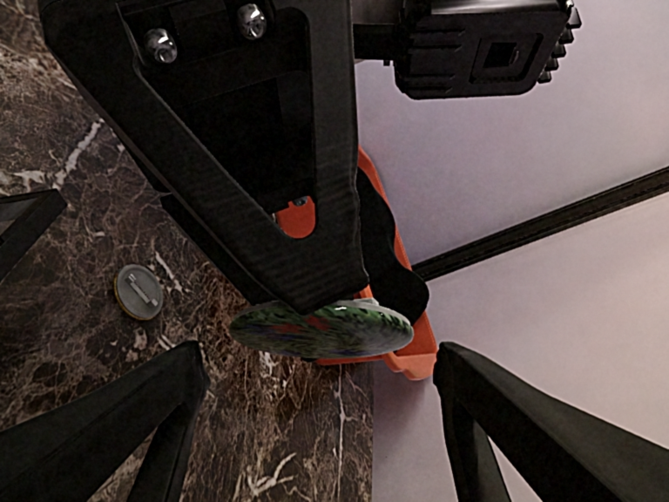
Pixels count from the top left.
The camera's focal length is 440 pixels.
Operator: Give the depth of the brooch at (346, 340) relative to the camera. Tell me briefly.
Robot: Roughly 9.8cm from the viewpoint.
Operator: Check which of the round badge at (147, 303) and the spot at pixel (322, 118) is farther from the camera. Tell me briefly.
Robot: The farther one is the round badge at (147, 303).
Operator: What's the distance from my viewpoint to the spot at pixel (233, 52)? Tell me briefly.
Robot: 9.7cm from the camera.
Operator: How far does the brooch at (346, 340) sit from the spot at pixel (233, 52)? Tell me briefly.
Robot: Roughly 6.8cm in a straight line.
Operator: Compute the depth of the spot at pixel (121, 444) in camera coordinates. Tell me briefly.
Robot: Depth: 6.6cm.
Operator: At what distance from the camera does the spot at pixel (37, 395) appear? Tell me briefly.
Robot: Close to 24.2cm.
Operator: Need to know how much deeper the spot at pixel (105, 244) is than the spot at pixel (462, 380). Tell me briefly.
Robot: Around 23.6cm, I think.
